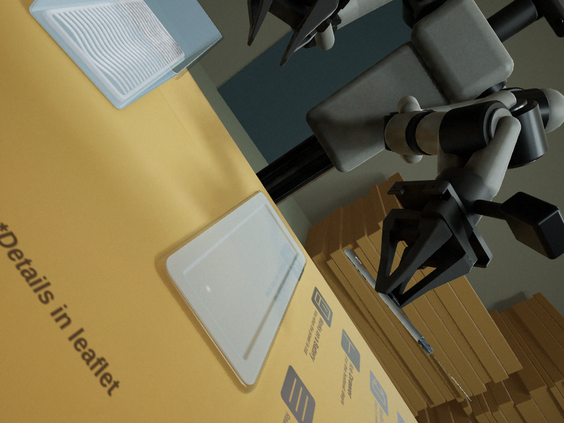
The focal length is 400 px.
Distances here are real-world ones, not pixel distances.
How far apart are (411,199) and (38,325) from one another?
0.321 meters

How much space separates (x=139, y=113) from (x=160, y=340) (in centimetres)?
22.5

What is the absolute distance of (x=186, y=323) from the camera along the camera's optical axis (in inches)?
10.98

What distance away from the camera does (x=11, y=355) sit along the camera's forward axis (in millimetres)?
171

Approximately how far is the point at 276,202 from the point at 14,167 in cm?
90.0

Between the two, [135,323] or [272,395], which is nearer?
[135,323]

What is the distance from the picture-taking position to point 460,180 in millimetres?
382

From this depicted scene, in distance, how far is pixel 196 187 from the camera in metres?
0.402

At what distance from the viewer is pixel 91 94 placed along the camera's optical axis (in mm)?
328

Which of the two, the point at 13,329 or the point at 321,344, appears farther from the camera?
the point at 321,344

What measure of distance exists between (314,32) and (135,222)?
293 mm

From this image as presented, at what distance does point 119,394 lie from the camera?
0.672 feet

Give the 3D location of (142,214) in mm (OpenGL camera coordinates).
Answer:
(-104, -2, -302)

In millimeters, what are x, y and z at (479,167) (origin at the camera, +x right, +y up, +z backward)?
(188, 42, -385)

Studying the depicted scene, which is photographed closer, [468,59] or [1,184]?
[1,184]

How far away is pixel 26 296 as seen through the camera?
0.190 meters

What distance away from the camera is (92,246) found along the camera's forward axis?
24.2 cm

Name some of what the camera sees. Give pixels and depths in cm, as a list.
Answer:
- clear plastic tray lid [258,267]: 41.5 cm
- silver box cutter [404,319]: 31.7 cm
